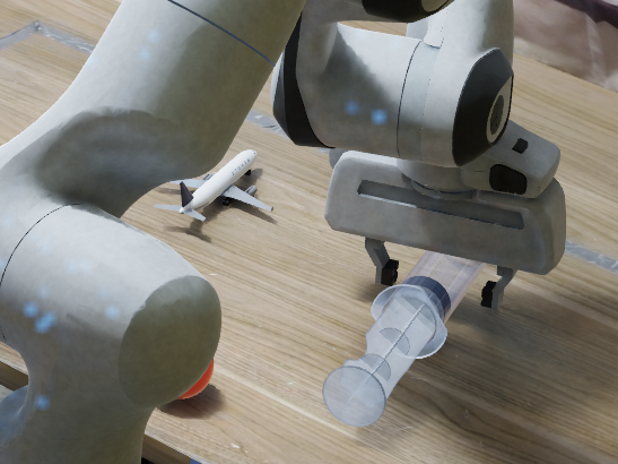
**Camera-wise, the spot at [166, 316] or the toy plane @ [203, 192], which is closer?**
spot at [166, 316]

**dist the spot at [64, 274] to the toy plane @ [203, 192], in feet?**
2.8

**which one closer to camera, the spot at [64, 274] or the syringe @ [366, 380]?**
spot at [64, 274]

**Is the spot at [61, 412] at less than 19 ft from the camera?**
yes

**For this image, is the camera closer to the spot at [140, 338] or not, when compared with the spot at [246, 349]?**
yes

**What's the z-distance of the spot at [609, 327] from the camera, in feet?**
10.1

